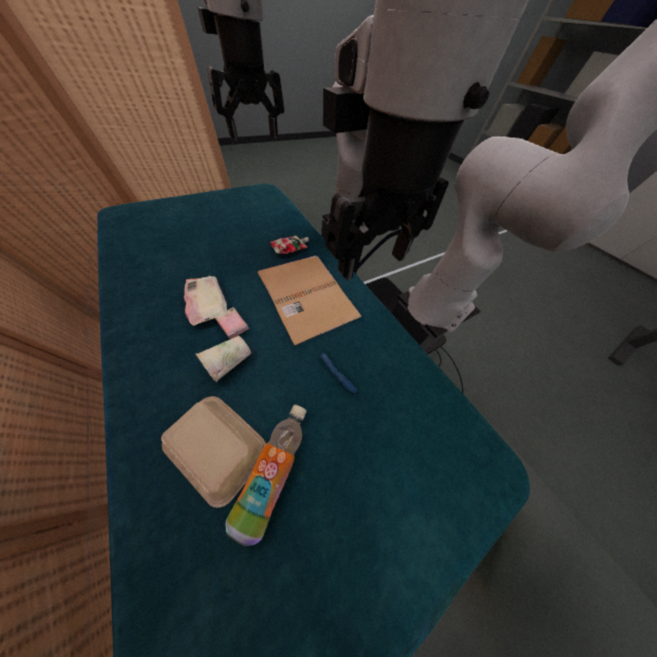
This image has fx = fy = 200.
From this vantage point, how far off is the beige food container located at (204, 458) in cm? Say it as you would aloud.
thirty-five centimetres
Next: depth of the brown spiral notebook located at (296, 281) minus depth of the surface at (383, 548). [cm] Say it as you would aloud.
thirty-one centimetres
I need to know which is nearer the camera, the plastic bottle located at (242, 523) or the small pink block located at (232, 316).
the plastic bottle
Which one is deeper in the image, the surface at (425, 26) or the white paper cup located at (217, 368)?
the white paper cup located at (217, 368)
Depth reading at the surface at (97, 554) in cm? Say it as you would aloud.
fifty-four centimetres
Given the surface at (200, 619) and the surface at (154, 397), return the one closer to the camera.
the surface at (200, 619)
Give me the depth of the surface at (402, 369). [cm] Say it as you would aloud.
fifty-two centimetres
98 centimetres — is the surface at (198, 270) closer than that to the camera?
yes
